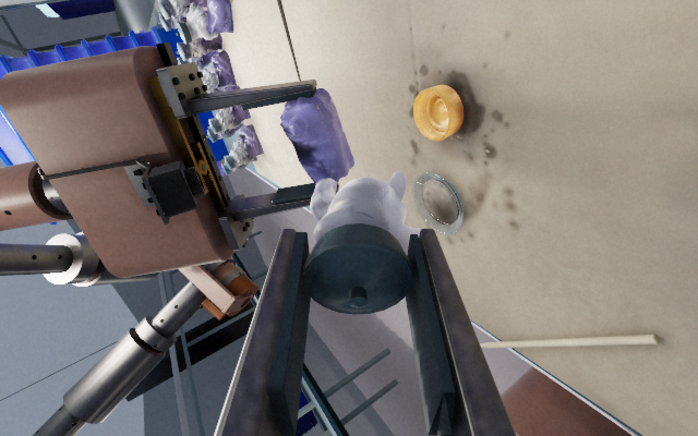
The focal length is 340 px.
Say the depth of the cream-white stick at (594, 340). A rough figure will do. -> 19 cm
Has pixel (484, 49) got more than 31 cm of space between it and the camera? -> No
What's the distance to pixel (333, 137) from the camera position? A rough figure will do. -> 21 cm
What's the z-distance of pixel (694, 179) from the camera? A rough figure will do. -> 13 cm
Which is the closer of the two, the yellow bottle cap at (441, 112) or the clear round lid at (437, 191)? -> The yellow bottle cap
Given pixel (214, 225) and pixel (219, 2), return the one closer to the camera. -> Pixel (214, 225)
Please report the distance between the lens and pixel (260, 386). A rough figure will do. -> 6 cm
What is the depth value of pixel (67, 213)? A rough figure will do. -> 24 cm
